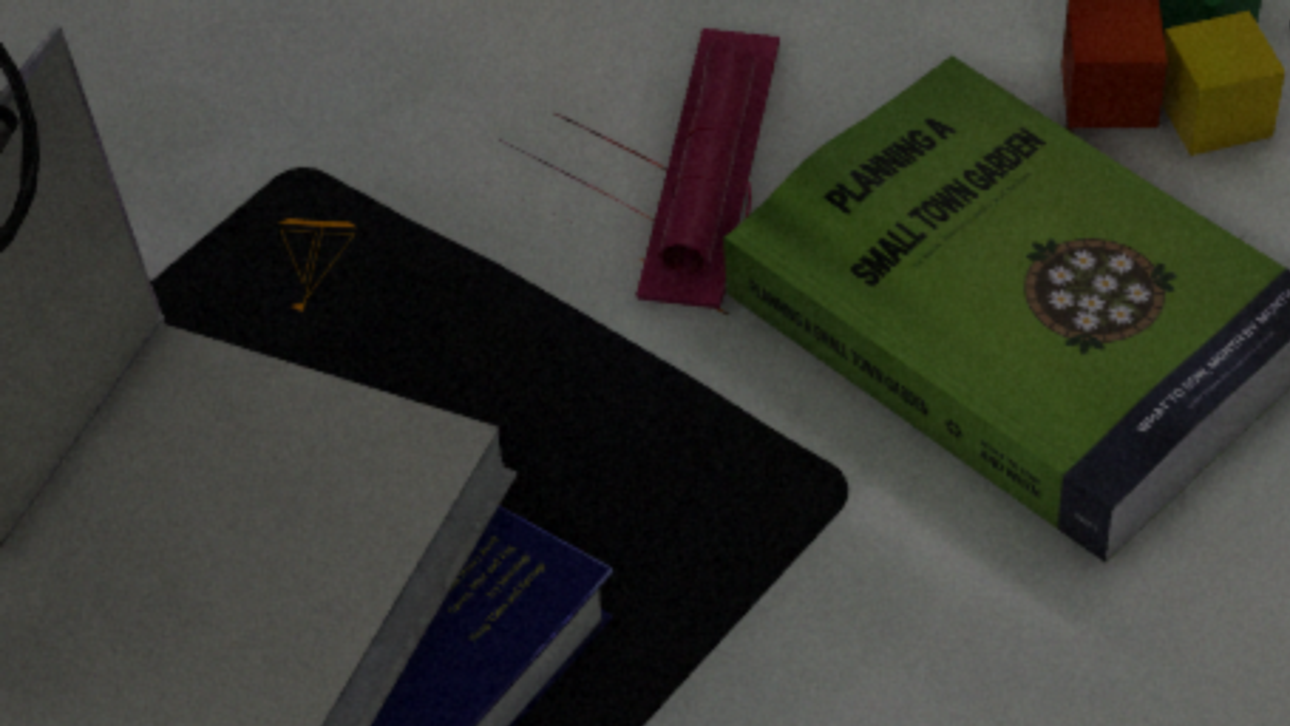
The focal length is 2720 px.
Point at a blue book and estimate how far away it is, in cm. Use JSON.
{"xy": [554, 605], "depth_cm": 123.8}
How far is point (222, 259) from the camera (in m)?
1.41
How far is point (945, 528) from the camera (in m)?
1.32
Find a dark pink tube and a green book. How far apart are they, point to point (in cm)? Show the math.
Dark pink tube: at (715, 80), depth ≈ 145.8 cm
Green book: at (1109, 285), depth ≈ 135.6 cm
Offset in the image plane ≈ 23.7 cm
Depth offset = 145.8 - 135.6 = 10.2 cm
Distance = √(offset in the image plane² + depth offset²) = √(23.7² + 10.2²) = 25.8 cm
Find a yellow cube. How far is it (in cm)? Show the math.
Position in the image: (1231, 106)
Opposite edges: (1208, 20), (1235, 144)
Span in pixels = √((1235 - 1208)² + (144 - 20)²) = 127 px
True span ≈ 6.8 cm
Distance from the camera = focal length × true span / span in pixels = 2720 × 6.8 / 127 = 145.6 cm
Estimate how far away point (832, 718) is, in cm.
125.5
